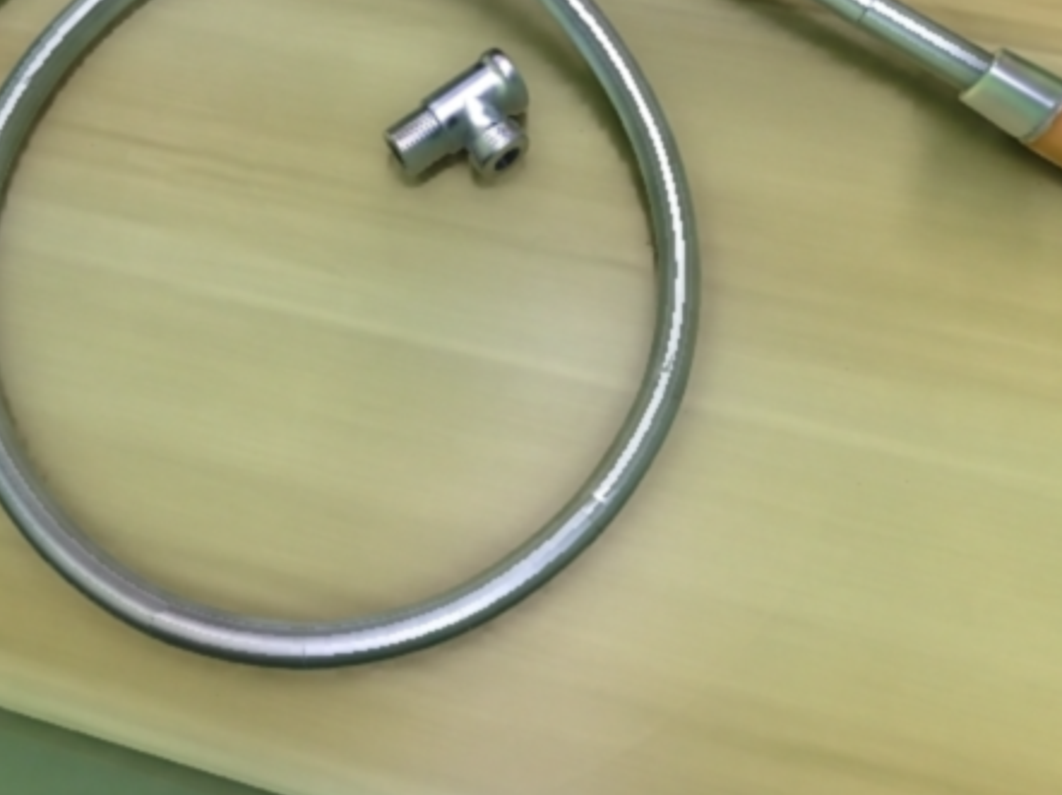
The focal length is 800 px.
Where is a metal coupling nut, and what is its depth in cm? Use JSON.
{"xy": [1010, 99], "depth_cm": 28.3}
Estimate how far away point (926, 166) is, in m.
0.302
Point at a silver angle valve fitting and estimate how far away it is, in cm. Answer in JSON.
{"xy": [431, 133], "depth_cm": 29.5}
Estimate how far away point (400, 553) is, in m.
0.270
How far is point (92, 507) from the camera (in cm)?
28.0
